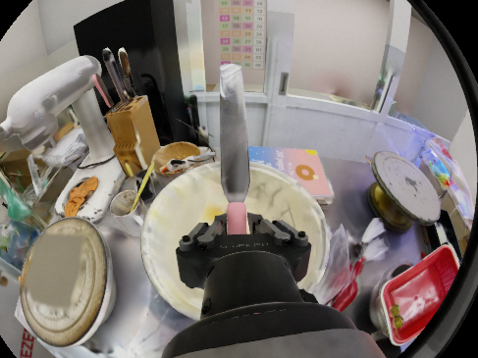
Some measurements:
The lateral offset of the cake turntable located at (404, 201) from the gripper fingertips is 44 cm to the right.
The wooden knife block located at (128, 137) appears at a camera distance of 48 cm.
Depth-wise, along the approach, the cake turntable located at (404, 201) lies in front of the fingers by 9 cm.
Centering the claw on the wooden knife block located at (128, 137) means moving it 30 cm to the left and 14 cm up.
